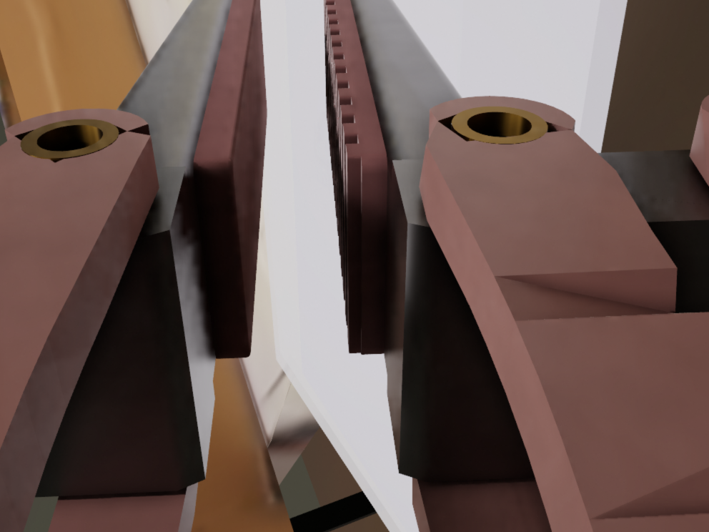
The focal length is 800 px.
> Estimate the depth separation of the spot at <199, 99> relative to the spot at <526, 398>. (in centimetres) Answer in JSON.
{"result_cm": 3.7}
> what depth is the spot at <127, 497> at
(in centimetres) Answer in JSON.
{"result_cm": 6.1}
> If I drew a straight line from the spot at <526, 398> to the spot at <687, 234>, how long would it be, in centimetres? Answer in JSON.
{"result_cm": 2.4}
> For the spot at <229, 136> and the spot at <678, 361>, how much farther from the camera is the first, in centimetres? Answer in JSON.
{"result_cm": 3.2}
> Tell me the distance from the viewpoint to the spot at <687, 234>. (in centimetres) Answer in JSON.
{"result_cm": 5.0}
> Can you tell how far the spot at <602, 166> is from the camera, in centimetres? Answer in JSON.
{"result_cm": 4.6}
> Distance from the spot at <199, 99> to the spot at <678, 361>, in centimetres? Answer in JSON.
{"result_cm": 4.9}
